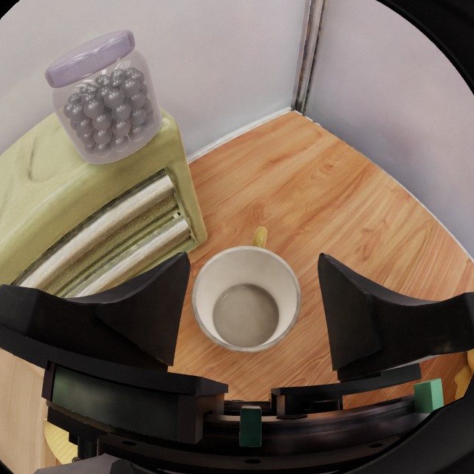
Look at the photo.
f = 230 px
1. What lateral correction lines the TCP up with the small jar at (95, 123)?
77 mm to the left, approximately.
2. Estimate the distance between the fingertips and the point at (459, 139).
401 mm from the fingertips.
3. Please report the distance between the lens and the small jar at (95, 123).
84 mm or so.
